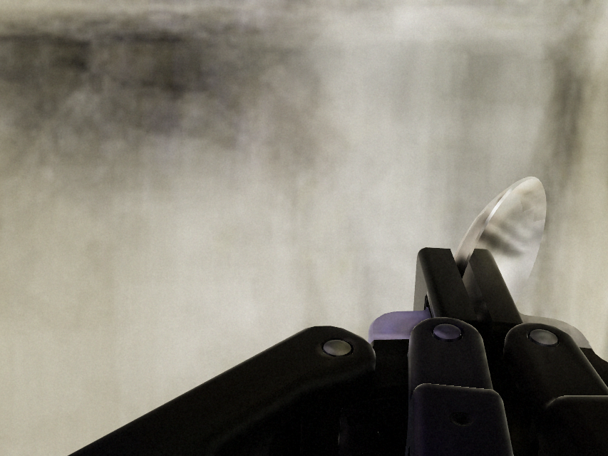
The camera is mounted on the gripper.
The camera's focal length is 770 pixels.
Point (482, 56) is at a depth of 24 cm.
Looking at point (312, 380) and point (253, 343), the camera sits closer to point (312, 380).
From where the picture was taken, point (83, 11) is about 20 cm away.
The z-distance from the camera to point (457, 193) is 25 cm.
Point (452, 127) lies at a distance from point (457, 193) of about 2 cm.
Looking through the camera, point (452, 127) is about 24 cm away.
